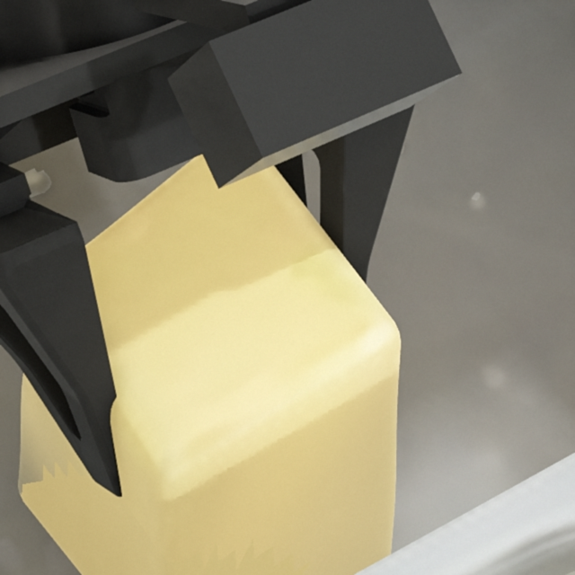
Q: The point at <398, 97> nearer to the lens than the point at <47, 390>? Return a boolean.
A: true
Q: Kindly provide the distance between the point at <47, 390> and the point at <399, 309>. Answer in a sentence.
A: The real-world distance between the point at <47, 390> and the point at <399, 309> is approximately 15.9 centimeters.
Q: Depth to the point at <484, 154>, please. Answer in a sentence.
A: The distance from the camera to the point at <484, 154> comes out to 66.2 centimeters.
